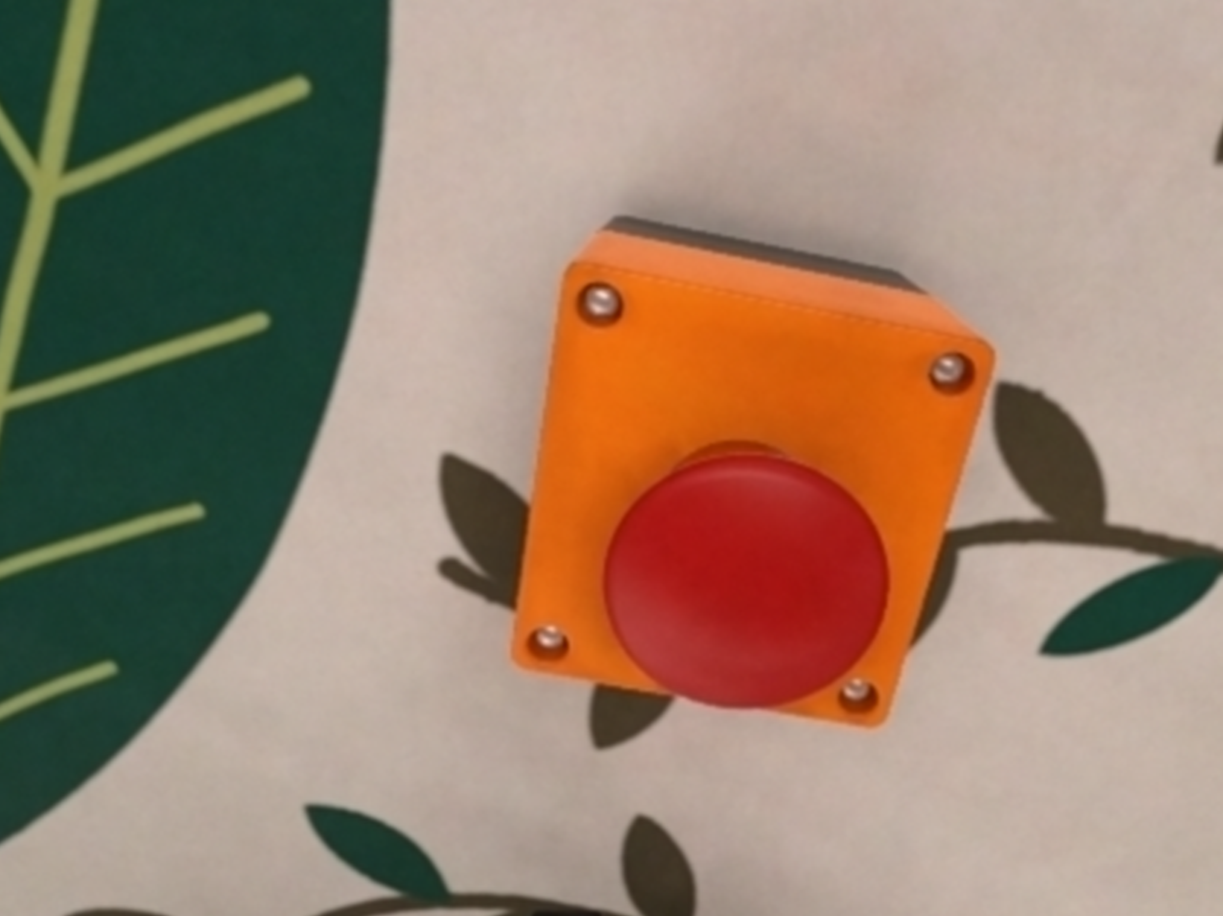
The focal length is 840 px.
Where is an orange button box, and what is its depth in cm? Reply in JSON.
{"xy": [655, 555], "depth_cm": 11.8}
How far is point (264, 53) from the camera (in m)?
0.18
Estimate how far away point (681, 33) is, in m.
0.18
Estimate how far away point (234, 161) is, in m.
0.19
